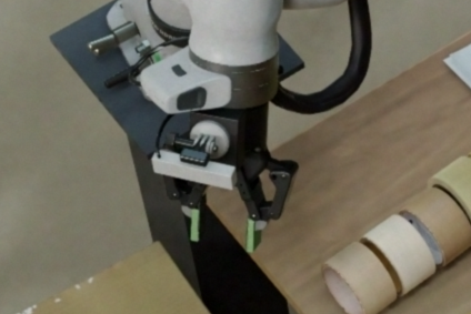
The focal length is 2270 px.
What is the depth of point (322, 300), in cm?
275.9
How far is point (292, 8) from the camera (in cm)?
228.3
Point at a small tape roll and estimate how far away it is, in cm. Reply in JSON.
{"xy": [368, 286], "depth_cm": 268.2}
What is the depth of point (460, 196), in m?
2.725
